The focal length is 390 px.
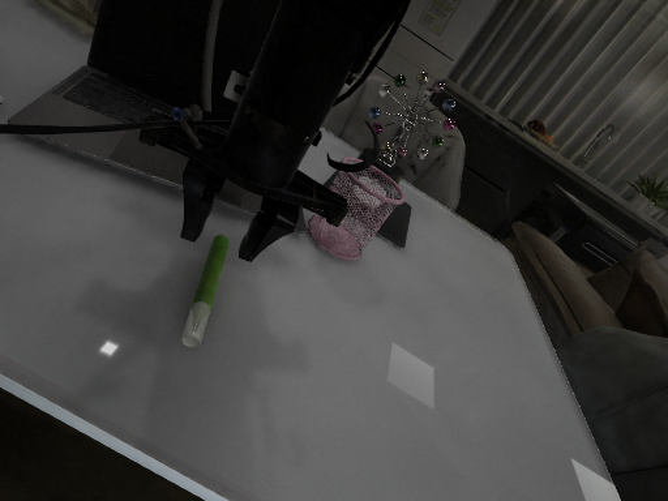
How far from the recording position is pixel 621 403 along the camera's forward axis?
761 millimetres

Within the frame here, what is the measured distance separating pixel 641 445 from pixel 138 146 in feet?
3.093

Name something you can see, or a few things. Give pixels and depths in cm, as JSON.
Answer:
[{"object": "pink pen holder", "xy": [326, 242], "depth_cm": 47.7}, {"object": "green pen", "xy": [212, 272], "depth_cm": 31.8}]

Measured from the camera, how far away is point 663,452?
0.677m

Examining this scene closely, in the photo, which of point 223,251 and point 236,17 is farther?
point 236,17

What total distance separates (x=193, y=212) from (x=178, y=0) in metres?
0.342

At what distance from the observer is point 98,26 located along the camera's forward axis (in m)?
0.476

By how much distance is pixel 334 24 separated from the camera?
8.53 inches

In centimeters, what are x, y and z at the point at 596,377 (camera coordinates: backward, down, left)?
(-79.6, 26.2, -54.2)

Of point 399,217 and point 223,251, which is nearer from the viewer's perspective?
point 223,251

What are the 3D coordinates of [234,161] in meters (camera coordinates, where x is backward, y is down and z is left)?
(-0.270, -0.062, 0.070)

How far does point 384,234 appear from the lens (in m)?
0.584

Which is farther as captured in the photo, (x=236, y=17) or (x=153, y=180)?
(x=236, y=17)

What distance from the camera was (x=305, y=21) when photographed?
21.5 centimetres

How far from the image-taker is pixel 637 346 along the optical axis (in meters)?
0.765

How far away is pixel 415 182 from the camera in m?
1.023

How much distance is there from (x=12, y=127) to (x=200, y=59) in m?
0.426

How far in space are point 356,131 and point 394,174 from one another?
313 mm
